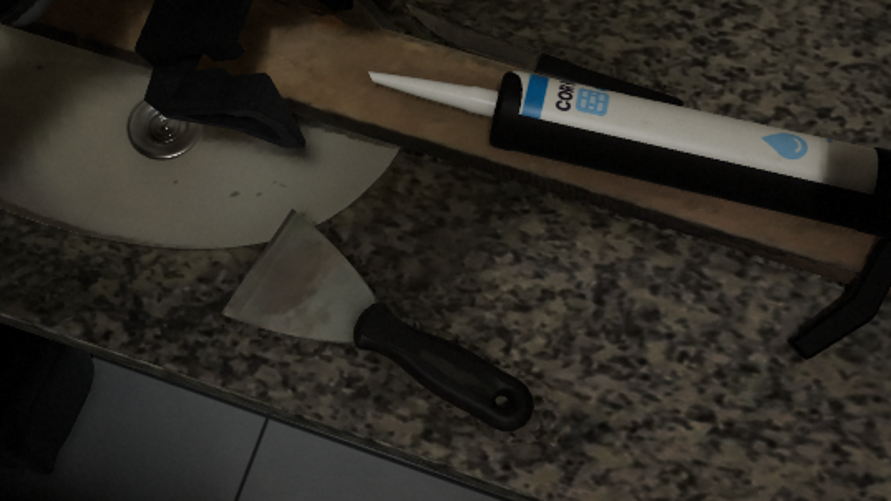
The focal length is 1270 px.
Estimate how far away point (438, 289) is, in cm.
78.9
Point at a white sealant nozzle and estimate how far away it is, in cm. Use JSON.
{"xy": [468, 95], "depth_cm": 78.8}
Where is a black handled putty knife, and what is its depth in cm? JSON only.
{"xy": [306, 284], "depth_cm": 78.3}
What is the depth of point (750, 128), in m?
0.76
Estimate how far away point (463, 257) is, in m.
0.80
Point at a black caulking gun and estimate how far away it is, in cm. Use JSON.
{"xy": [870, 297], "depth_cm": 74.9}
